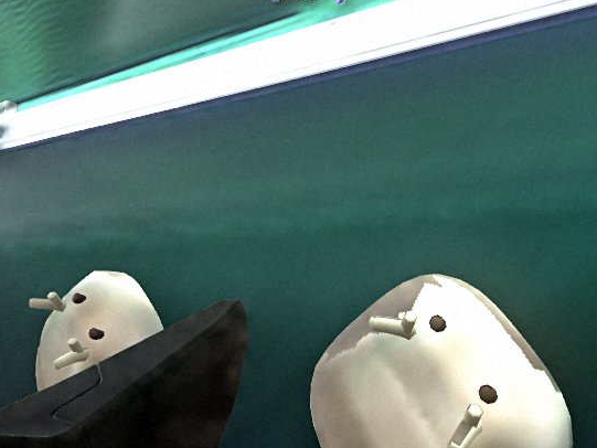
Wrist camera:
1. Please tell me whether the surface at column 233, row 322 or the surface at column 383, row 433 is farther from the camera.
The surface at column 383, row 433.
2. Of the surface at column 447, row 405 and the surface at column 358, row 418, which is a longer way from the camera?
The surface at column 358, row 418.
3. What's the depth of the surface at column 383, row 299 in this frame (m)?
0.222 metres.
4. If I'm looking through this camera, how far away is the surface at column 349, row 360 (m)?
0.209 metres.
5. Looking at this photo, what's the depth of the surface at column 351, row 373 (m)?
0.207 metres.
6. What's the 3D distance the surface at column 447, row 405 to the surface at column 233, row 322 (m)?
0.103 metres.
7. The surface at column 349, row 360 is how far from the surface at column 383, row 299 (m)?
0.031 metres.
